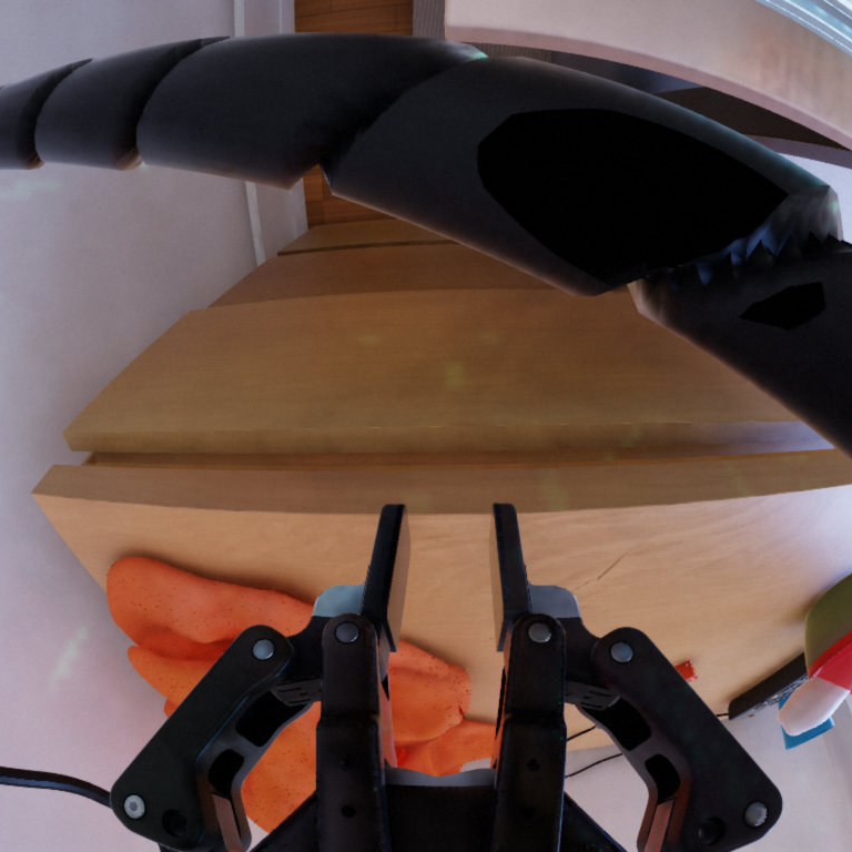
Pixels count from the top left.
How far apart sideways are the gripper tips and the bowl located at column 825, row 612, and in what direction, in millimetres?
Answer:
Right by 287 millimetres.
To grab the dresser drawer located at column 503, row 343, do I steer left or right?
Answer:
Right.
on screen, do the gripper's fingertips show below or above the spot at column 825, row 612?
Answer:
Above.
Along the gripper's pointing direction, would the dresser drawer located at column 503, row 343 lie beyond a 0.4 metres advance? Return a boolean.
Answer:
False
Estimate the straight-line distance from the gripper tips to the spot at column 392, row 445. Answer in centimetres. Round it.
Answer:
10 centimetres.
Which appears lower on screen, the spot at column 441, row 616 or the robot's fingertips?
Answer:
The spot at column 441, row 616.
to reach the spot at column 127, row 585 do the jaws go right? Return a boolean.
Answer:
False
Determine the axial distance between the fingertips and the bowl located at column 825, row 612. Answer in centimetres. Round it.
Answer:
2 centimetres.
